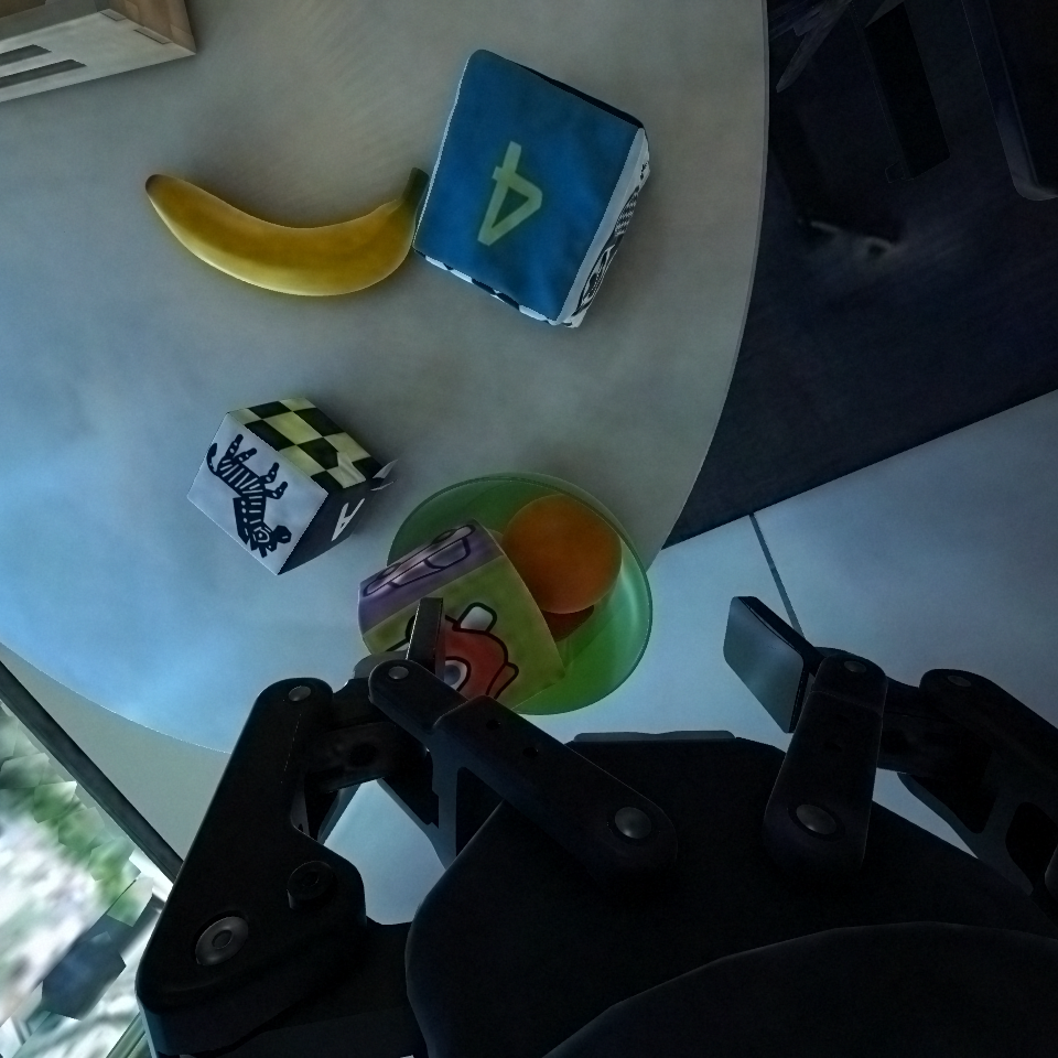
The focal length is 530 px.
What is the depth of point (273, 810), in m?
0.077
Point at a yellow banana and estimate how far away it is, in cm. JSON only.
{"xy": [337, 256], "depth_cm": 29.6}
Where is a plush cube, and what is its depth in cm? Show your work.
Pixel: (507, 140)
Opposite edges: (438, 152), (624, 232)
Span in the image = sqrt((624 - 438)^2 + (232 - 152)^2) = 202 px
True span ≈ 8.6 cm
Depth = focal length * true span / span in the image = 530 * 8.6 / 202 = 22.6 cm
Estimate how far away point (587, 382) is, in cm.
32.4
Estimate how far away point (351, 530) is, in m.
0.397
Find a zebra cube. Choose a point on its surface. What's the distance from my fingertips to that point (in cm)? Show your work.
Where the fingertips would meet: pixel (579, 609), depth ≈ 17.4 cm
Zebra cube: pixel (279, 471), depth ≈ 31.2 cm
Ahead = object depth - fingertip depth = 31.2 - 17.4 = 13.8 cm
Right of the fingertips ≈ -15.6 cm
Down from the fingertips ≈ -6.0 cm
Distance = sqrt(ahead^2 + right^2 + down^2) = sqrt(13.8^2 + (-15.6)^2 + (-6.0)^2) = 21.7 cm
